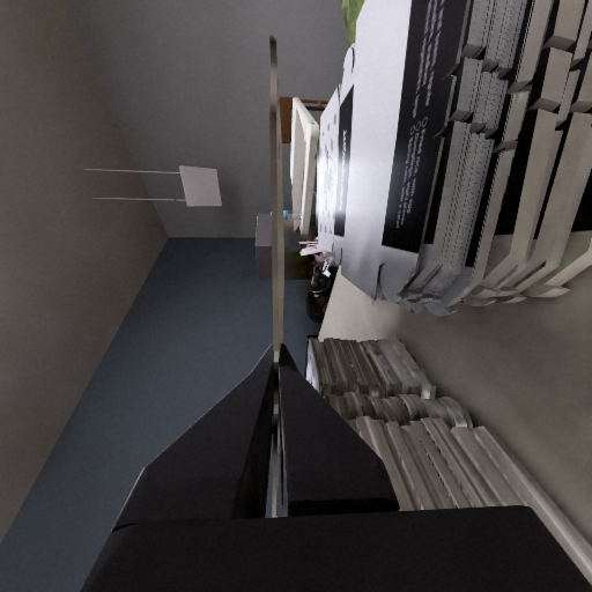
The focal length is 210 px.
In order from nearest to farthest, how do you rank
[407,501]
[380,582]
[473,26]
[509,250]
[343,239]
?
[380,582]
[473,26]
[509,250]
[407,501]
[343,239]

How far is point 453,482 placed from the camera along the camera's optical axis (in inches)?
6.28

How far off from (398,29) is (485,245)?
0.164 m

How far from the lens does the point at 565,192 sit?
12.1 centimetres

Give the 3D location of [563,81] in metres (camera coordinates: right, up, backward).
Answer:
(0.137, 0.110, -0.108)

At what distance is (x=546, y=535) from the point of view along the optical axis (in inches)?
1.26

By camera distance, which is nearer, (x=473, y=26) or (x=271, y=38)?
(x=271, y=38)

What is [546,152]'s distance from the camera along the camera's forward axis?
115mm

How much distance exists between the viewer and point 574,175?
11.9 cm

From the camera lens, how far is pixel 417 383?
0.845ft

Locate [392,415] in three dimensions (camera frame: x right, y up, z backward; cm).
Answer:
(10.0, -12.4, -21.7)

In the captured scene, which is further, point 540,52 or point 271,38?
point 540,52

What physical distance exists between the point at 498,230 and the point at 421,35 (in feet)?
0.420

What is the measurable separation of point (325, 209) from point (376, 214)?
19.5cm

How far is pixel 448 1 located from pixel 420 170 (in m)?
0.076

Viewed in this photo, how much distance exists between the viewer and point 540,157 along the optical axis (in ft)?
0.380

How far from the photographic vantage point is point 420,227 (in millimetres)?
135

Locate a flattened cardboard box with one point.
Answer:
[466,275]
